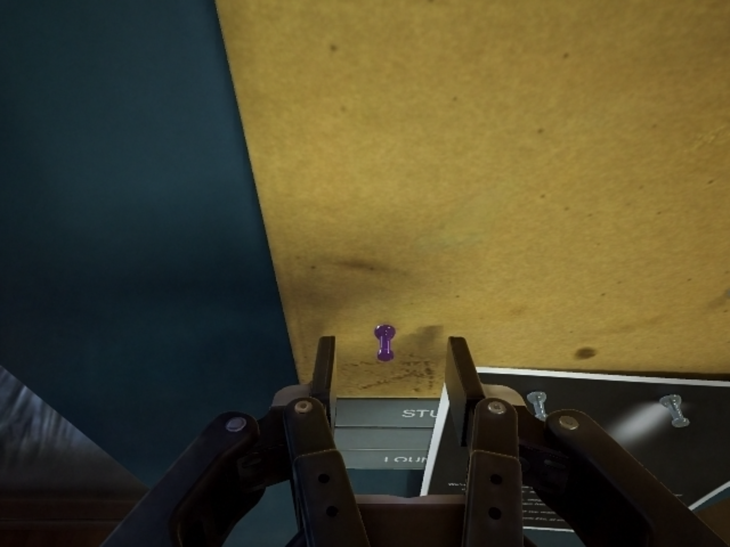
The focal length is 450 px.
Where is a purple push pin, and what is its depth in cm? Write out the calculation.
Pixel: (382, 333)
Edges: (384, 325), (384, 361)
Size in the image = 361 - 325 = 36 px
True size ≈ 1.5 cm
Distance from the camera = focal length · true size / size in the image = 450 · 1.5 / 36 = 18.8 cm
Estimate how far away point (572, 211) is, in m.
0.143
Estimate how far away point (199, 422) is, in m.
0.301
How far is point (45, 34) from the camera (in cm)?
11.6
